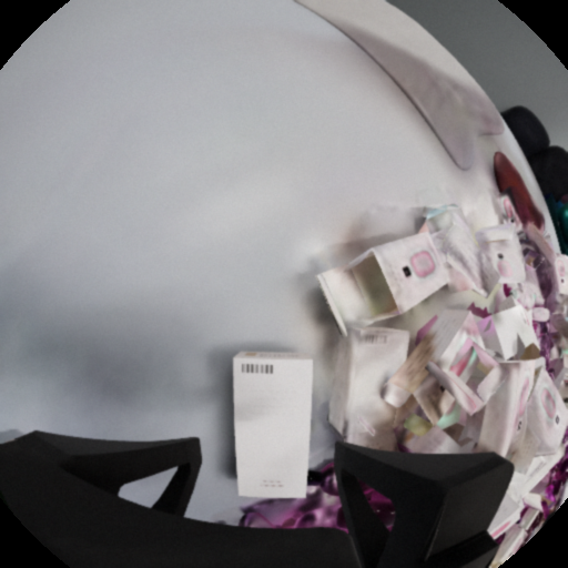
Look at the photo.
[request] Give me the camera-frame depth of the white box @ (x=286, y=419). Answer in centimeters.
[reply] 13.4
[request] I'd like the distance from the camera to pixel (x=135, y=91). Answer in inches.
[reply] 6.6
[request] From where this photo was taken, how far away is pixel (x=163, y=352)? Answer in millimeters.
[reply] 153
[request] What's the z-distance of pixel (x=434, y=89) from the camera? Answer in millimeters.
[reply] 269
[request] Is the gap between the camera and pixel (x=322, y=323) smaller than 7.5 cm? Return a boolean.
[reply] False
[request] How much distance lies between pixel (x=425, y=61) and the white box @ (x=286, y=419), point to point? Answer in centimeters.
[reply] 63.4
